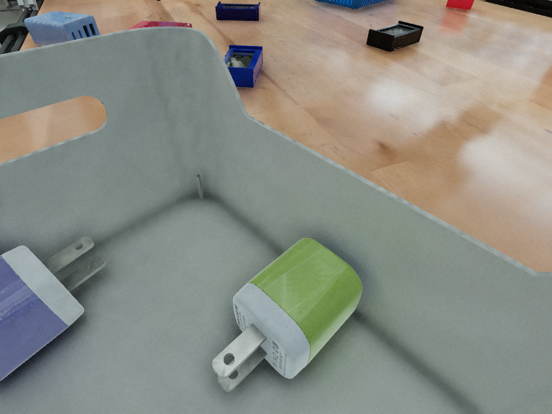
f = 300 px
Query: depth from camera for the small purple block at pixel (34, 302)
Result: ~96 millimetres.
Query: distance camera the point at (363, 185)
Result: ~93 millimetres.
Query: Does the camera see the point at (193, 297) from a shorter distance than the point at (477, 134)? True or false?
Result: True.
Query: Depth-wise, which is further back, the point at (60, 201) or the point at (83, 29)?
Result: The point at (83, 29).
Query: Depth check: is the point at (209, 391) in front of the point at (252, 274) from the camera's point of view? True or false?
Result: True.
